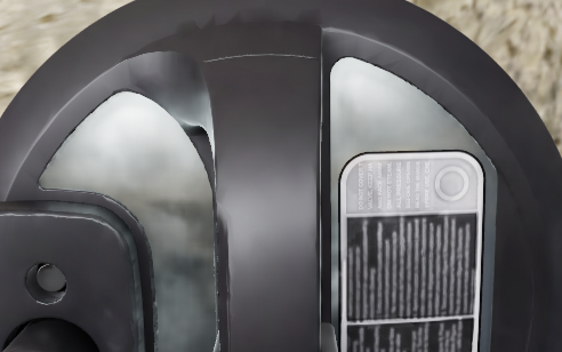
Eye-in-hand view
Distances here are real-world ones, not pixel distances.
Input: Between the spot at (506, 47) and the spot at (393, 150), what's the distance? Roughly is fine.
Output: ~14 cm
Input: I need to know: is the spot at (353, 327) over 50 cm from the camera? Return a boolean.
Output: false
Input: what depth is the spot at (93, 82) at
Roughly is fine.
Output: ~22 cm
